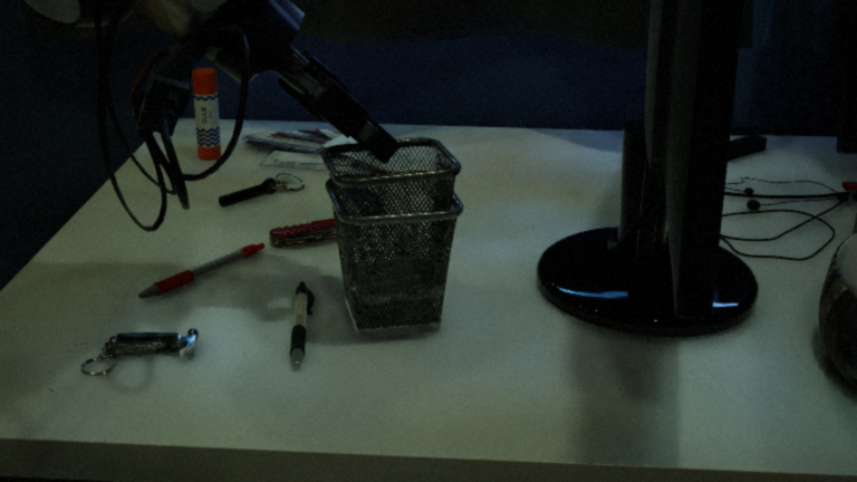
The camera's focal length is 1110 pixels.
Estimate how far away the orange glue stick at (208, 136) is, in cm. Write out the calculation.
Physical span: about 7.7 cm
Opposite edges: (205, 94), (210, 160)
Span in the image = sqrt((210 - 205)^2 + (160 - 94)^2) = 66 px
Distance from the camera = focal length * physical span / span in the image = 1110 * 7.7 / 66 = 129.5 cm
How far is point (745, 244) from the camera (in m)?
1.07
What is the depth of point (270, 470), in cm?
74.7
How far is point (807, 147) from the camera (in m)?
1.36
